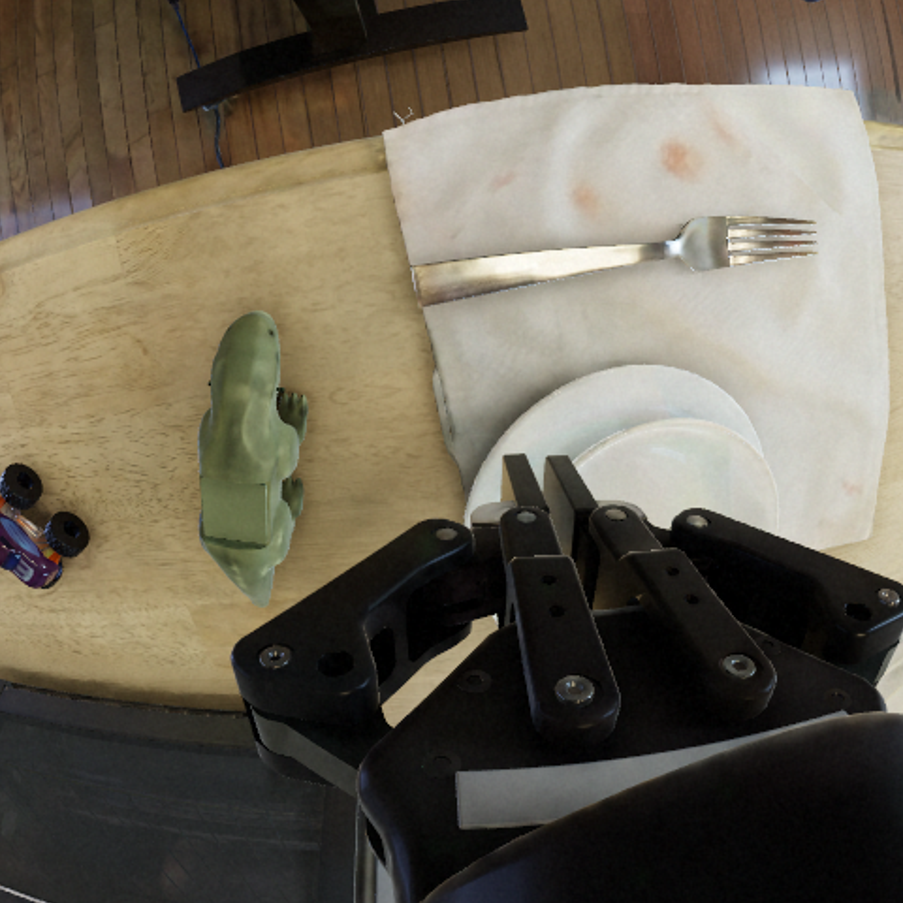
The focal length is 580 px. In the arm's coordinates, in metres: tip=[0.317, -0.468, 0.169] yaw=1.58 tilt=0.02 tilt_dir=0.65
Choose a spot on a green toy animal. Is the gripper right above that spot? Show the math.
Green toy animal: pixel (251, 450)
Spot straight below the gripper: (490, 381)
Gap right in the picture ≈ -0.104 m
Gap up in the picture ≈ -0.012 m
Picture right, in the arm's axes = (cos(yaw), sin(yaw)) = (cos(1.58), sin(1.58)) = (-0.009, 1.000)
Picture up, in the arm's axes = (-sin(yaw), cos(yaw)) = (-1.000, -0.009)
Move = gap right × picture right + gap up × picture up = -0.104 × (-0.009, 1.000) + (-0.012) × (-1.000, -0.009) = (0.013, -0.104) m
New position = tip + move = (0.317, -0.468) + (0.013, -0.104) = (0.330, -0.572) m
Distance to move = √(0.013² + (-0.104)²) = 0.105 m
Lined up (within 0.02 m)? 0.105 ≥ 0.02, so no
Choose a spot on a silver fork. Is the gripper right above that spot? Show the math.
Silver fork: pixel (482, 271)
Spot straight below the gripper: (490, 381)
Gap right in the picture ≈ -0.005 m
Gap up in the picture ≈ 0.053 m
Picture right, in the arm's axes = (cos(yaw), sin(yaw)) = (cos(1.58), sin(1.58)) = (-0.009, 1.000)
Picture up, in the arm's axes = (-sin(yaw), cos(yaw)) = (-1.000, -0.009)
Move = gap right × picture right + gap up × picture up = -0.005 × (-0.009, 1.000) + 0.053 × (-1.000, -0.009) = (-0.053, -0.005) m
New position = tip + move = (0.317, -0.468) + (-0.053, -0.005) = (0.264, -0.473) m
Distance to move = √((-0.053)² + (-0.005)²) = 0.053 m
Lined up (within 0.02 m)? 0.053 ≥ 0.02, so no
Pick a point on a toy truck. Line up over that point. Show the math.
Toy truck: pixel (23, 555)
Spot straight below the gripper: (490, 381)
Gap right in the picture ≈ -0.258 m
Gap up in the picture ≈ -0.081 m
Picture right, in the arm's axes = (cos(yaw), sin(yaw)) = (cos(1.58), sin(1.58)) = (-0.009, 1.000)
Picture up, in the arm's axes = (-sin(yaw), cos(yaw)) = (-1.000, -0.009)
Move = gap right × picture right + gap up × picture up = -0.258 × (-0.009, 1.000) + (-0.081) × (-1.000, -0.009) = (0.083, -0.257) m
New position = tip + move = (0.317, -0.468) + (0.083, -0.257) = (0.400, -0.725) m
Distance to move = √(0.083² + (-0.257)²) = 0.270 m
Lined up to begin with (within 0.02 m)? 0.270 ≥ 0.02, so no
